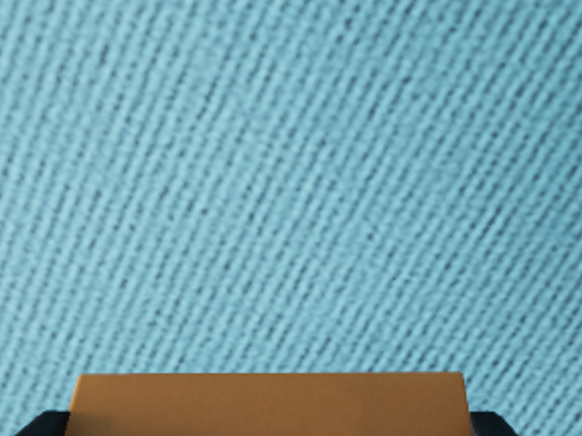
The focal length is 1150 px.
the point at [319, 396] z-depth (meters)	0.118
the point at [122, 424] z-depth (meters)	0.116
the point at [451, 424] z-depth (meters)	0.114
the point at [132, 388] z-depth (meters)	0.120
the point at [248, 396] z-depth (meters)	0.119
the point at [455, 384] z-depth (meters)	0.119
